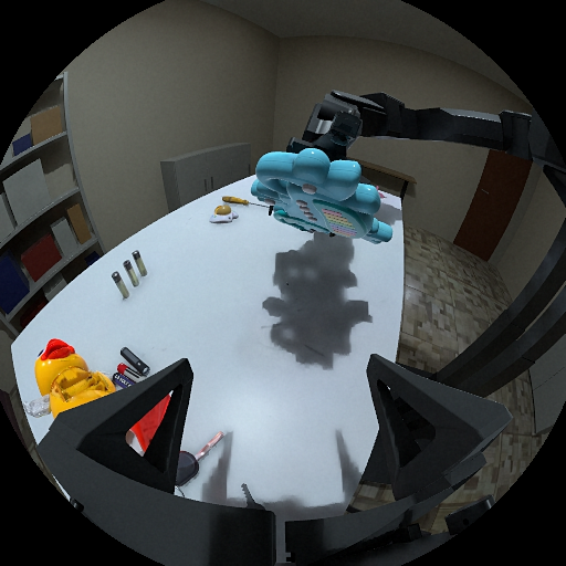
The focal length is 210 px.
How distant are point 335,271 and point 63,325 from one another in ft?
1.667

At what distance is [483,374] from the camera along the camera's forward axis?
305 mm

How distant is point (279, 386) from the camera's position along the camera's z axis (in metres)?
0.215

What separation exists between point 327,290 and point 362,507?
1.157 m

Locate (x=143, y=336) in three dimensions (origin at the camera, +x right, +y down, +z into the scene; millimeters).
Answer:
(-192, 74, 239)

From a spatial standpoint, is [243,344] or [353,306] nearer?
[243,344]

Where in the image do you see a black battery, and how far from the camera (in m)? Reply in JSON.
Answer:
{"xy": [136, 363], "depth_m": 0.197}

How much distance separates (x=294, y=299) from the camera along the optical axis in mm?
311

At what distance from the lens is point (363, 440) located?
16.8 cm

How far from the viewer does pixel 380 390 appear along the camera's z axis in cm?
8.9

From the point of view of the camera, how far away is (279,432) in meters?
0.176

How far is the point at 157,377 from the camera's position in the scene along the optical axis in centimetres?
7.3

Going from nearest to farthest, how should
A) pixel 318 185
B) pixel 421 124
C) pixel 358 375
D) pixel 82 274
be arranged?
1. pixel 318 185
2. pixel 358 375
3. pixel 82 274
4. pixel 421 124

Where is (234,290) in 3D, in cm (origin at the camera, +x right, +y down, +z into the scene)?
(-7.3, 1.1, 31.6)

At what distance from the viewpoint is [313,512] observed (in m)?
0.112

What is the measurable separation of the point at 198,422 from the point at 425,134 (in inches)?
27.72

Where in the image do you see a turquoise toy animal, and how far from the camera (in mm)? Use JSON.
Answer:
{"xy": [325, 200], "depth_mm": 146}

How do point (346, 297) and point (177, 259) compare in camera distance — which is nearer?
point (346, 297)

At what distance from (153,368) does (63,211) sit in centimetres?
173.7
